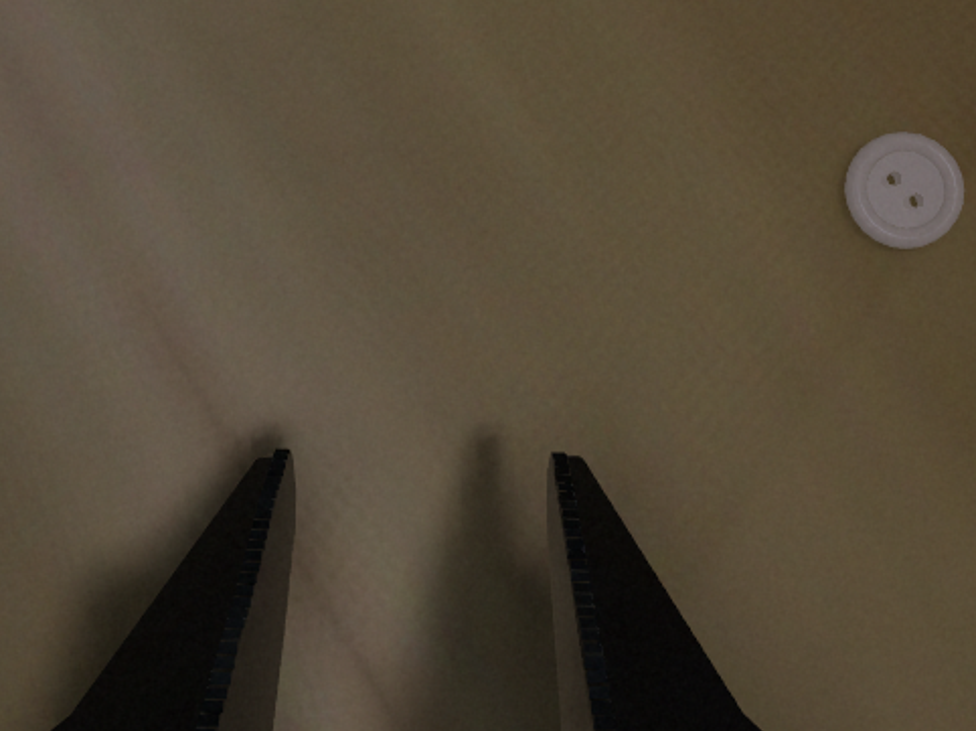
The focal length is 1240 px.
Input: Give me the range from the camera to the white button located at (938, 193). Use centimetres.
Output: Estimated at 12.1 centimetres.
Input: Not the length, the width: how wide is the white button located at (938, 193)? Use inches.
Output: That'd be about 0.5 inches.
